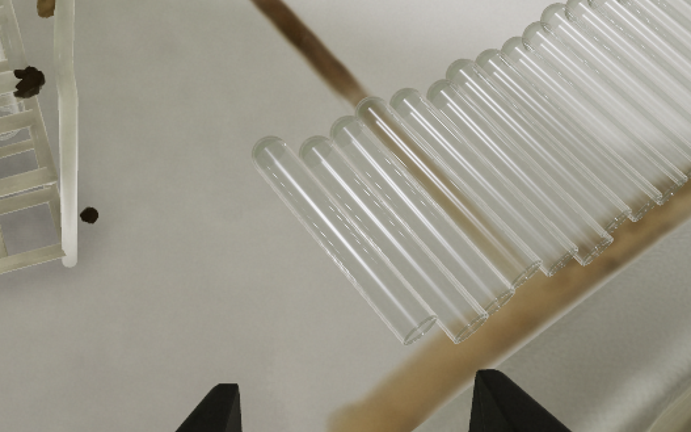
Please tell me the depth of the clear glass tube near (x=279, y=172) as seen from the camera. I need it in millimetres.
227 mm
Is it the case that pixel (x=552, y=349) lies farther from the camera than pixel (x=60, y=74)? Return a boolean.
True
What distance is pixel (x=618, y=414) from the camera at (millimetres)?
211 mm
How far are pixel (x=686, y=252) and pixel (x=60, y=74) from each other (millimetres)?
181 mm
At what distance from the camera does pixel (x=665, y=269) appear (millimetres)?
239 mm
If you measured straight from pixel (x=614, y=389) to the clear glass tube near (x=279, y=172) with a ruler, what would you get (millimetres)?
105 mm
Can you tell how far pixel (x=628, y=357) is from the camera (millimetres)?
221 mm
